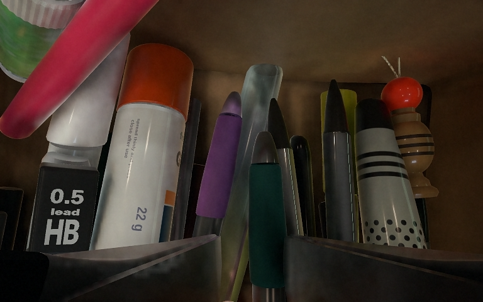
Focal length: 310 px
the grey mechanical pencil at (334, 173) from gripper fingertips: 3.3 cm
Up/down (gripper camera) from the gripper axis to the wooden figure ornament at (412, 142): up
required lateral move for the wooden figure ornament at (412, 142): right
Vertical direction from the gripper's centerline to the pink marker at (107, 33) in wrist view: up
L/R offset from the jaws to the purple gripped pen at (224, 156): 0.8 cm to the left
Wrist-cam up/down from the gripper's centerline toward the purple gripped pen at (224, 156): up
the pink marker at (107, 33) offset from gripper (L/R): 3.1 cm to the left
